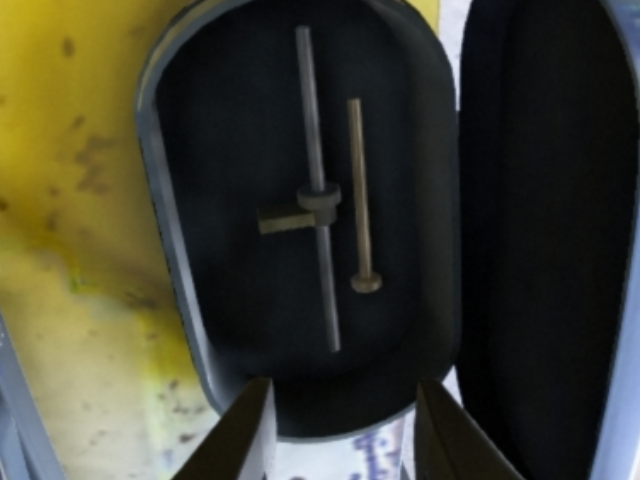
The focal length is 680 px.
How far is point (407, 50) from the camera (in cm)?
14.2
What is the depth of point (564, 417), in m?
0.115
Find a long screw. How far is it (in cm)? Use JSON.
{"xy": [366, 285], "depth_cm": 15.7}
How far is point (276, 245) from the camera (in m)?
0.158
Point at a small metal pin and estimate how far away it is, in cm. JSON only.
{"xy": [278, 218], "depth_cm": 14.7}
